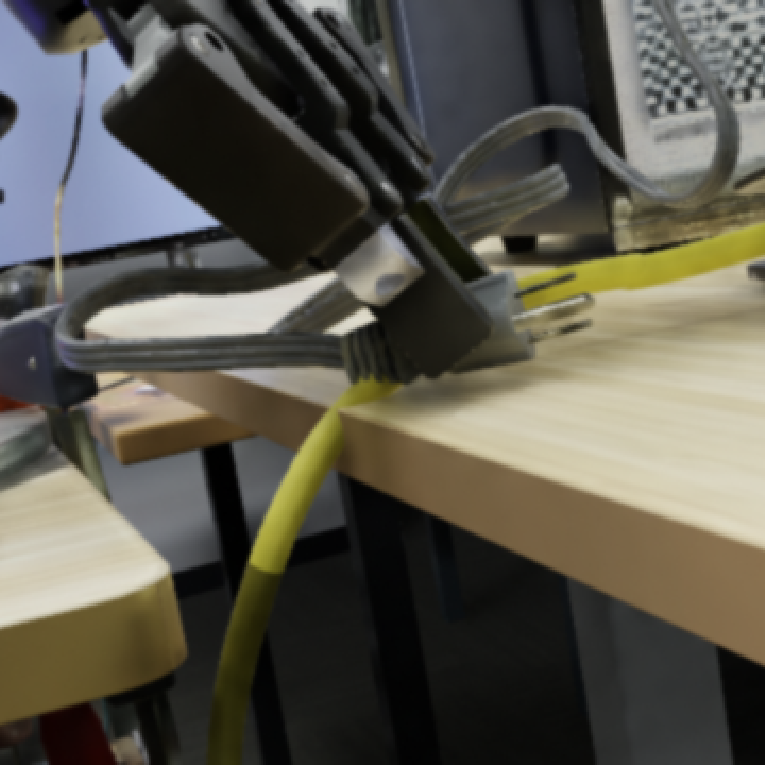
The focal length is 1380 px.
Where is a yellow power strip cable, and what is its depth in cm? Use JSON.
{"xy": [266, 570], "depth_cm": 36.3}
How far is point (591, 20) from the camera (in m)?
0.570
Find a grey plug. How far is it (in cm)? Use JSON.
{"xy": [500, 290], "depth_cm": 35.4}
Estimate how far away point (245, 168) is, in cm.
30.8
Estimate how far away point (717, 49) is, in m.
0.581
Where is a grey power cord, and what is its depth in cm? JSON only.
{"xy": [196, 355], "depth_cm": 37.8}
